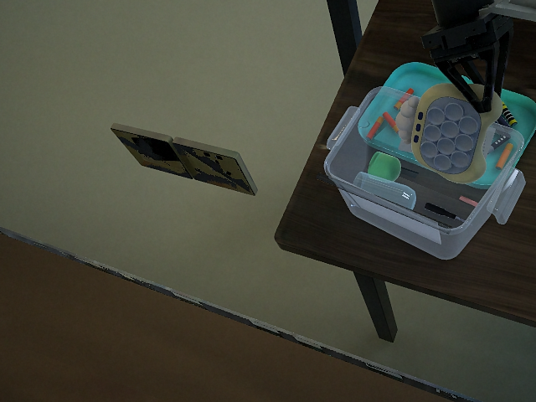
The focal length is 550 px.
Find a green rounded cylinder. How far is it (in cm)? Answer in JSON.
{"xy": [382, 167], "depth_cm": 80.5}
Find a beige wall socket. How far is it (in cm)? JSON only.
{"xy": [236, 174], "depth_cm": 63.9}
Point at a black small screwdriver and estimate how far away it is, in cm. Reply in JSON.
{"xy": [440, 212], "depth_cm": 78.1}
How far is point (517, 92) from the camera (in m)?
0.85
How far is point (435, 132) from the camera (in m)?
0.63
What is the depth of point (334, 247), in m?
0.81
